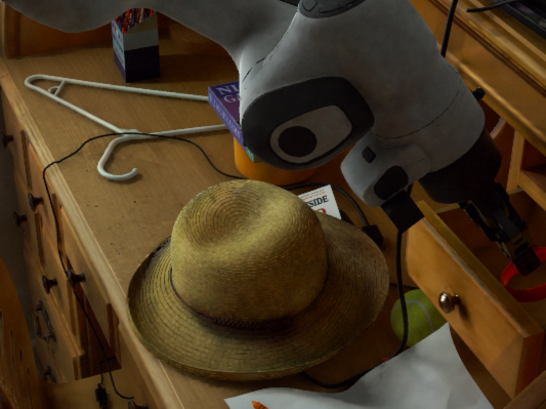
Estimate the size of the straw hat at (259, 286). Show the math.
Actual size ≈ 22.3 cm
Edges: (210, 379), (305, 201)
Size in the image = √((305 − 210)² + (379 − 201)²) = 202 px
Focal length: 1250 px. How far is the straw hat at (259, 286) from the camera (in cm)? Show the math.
Depth = focal length × actual size ÷ size in the image = 1250 × 22.3 ÷ 202 = 138.0 cm
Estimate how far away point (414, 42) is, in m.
1.003
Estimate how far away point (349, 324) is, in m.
1.390
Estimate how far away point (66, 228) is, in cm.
171.3
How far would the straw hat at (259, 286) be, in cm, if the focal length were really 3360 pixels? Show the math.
Depth = focal length × actual size ÷ size in the image = 3360 × 22.3 ÷ 202 = 370.9 cm
